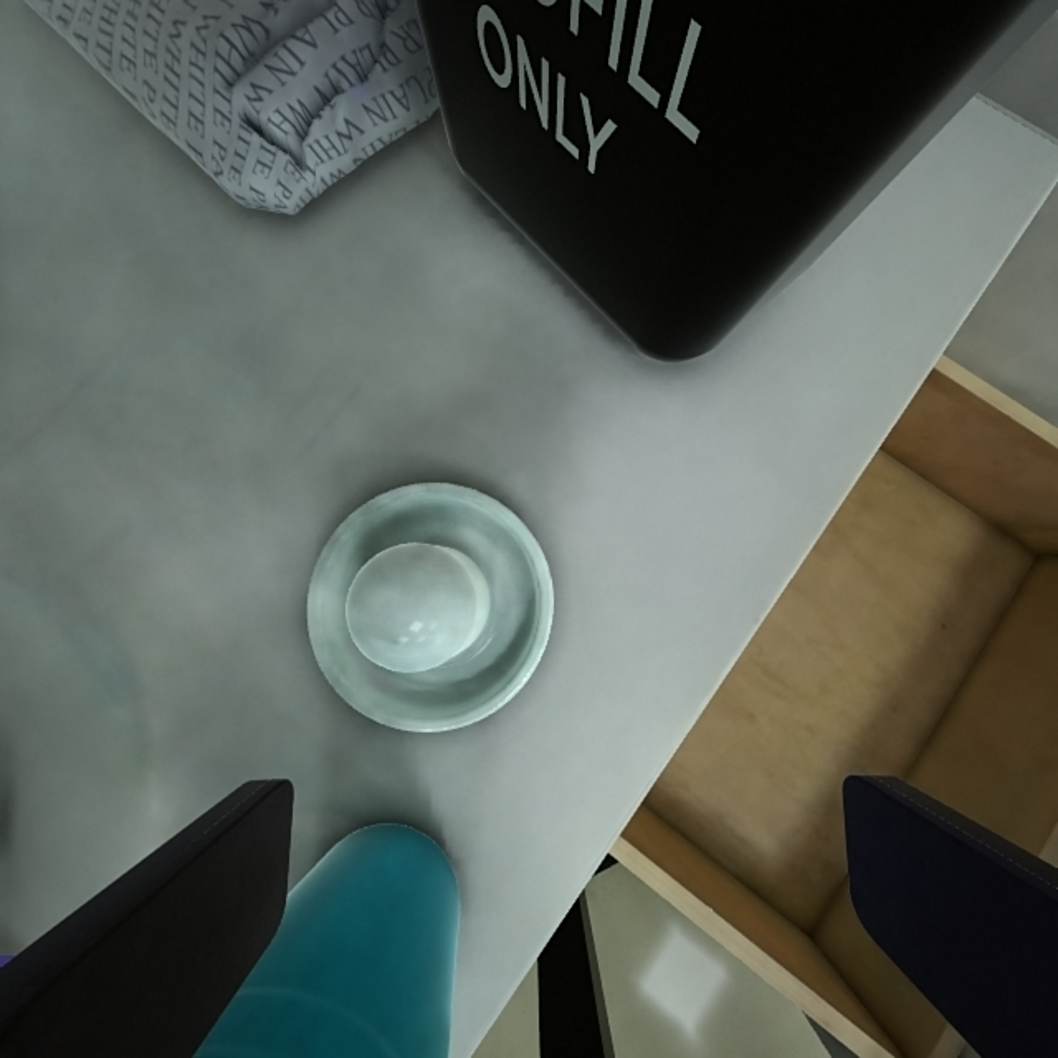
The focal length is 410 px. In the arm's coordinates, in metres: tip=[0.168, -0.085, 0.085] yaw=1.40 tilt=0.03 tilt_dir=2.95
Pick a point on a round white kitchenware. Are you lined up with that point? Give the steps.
Round white kitchenware: at (384, 632)
Going straight down, the gripper lands at: (543, 673)
Gap right in the image ≈ -0.049 m
Gap up in the image ≈ 0.025 m
Image right, in the arm's axes = (cos(yaw), sin(yaw)) = (cos(1.40), sin(1.40)) = (0.170, 0.985)
Image up, in the arm's axes = (-sin(yaw), cos(yaw)) = (-0.985, 0.170)
Move = gap right × image right + gap up × image up = -0.049 × (0.170, 0.985) + 0.025 × (-0.985, 0.170) = (-0.033, -0.044) m
Target = tip + move = (0.168, -0.085) + (-0.033, -0.044) = (0.135, -0.129) m
Distance to move = √((-0.033)² + (-0.044)²) = 0.055 m
Lined up (within 0.02 m)? 0.055 ≥ 0.02, so no
